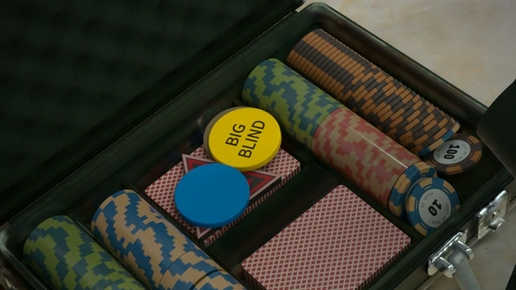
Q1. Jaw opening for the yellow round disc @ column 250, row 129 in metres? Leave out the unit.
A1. 0.049

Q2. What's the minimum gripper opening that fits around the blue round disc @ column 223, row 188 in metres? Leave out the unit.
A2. 0.049

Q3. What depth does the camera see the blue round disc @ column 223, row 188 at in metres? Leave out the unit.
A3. 0.712

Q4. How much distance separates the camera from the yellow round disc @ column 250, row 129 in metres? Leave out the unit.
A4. 0.738

